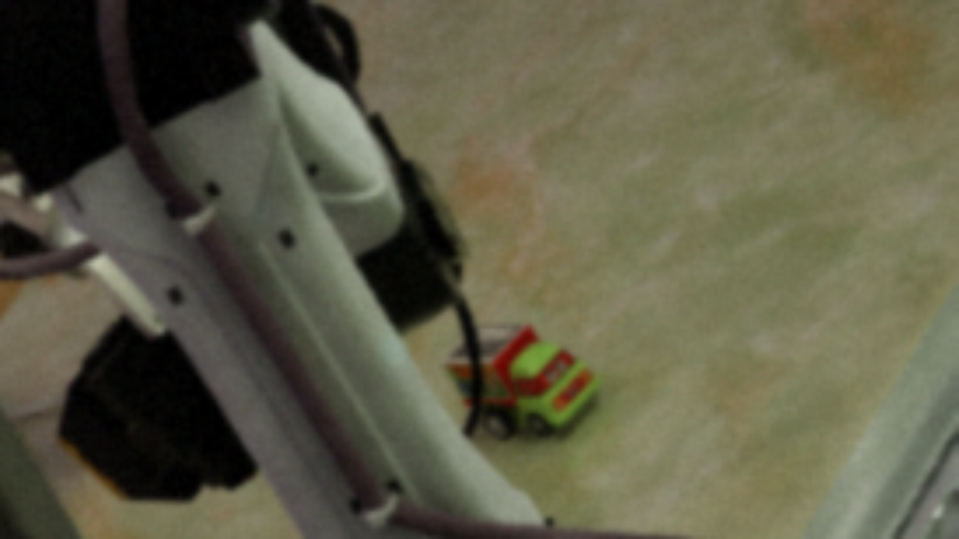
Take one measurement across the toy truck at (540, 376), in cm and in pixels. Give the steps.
Physical size ≈ 3.9 cm
Opposite edges: (537, 336), (545, 437)
Size in pixels = √((545 - 537)² + (437 - 336)²) = 101 px
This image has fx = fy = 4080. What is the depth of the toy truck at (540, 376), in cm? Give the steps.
Distance from the camera = focal length · physical size / size in pixels = 4080 · 3.9 / 101 = 157.5 cm
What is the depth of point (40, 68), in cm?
102.6
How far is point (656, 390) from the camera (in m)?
1.567
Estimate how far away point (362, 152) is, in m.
1.221
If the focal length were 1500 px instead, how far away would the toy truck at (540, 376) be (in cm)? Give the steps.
Distance from the camera = focal length · physical size / size in pixels = 1500 · 3.9 / 101 = 57.9 cm
